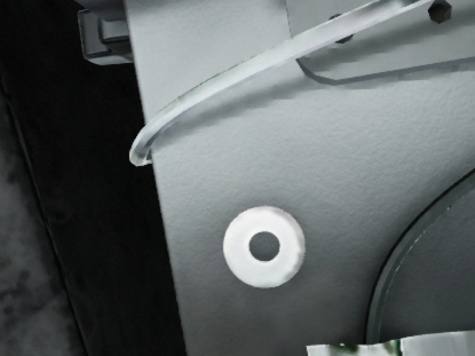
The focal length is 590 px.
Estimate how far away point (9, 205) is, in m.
0.19
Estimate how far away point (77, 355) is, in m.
0.19
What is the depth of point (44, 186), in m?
0.19
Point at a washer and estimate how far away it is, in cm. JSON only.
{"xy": [289, 259], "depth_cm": 16.2}
